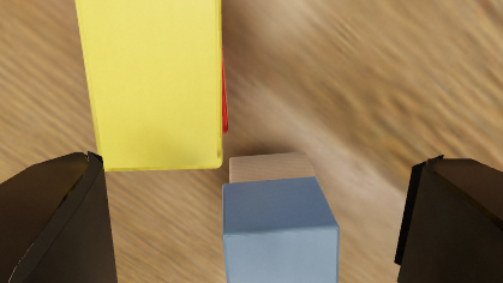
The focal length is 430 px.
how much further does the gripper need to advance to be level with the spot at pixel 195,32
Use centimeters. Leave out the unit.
2.6
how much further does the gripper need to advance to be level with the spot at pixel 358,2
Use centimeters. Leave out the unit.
8.6
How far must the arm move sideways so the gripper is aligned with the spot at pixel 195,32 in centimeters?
left 1.2
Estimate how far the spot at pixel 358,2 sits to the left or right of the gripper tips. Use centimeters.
right 3.9
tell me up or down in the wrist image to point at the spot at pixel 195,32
up
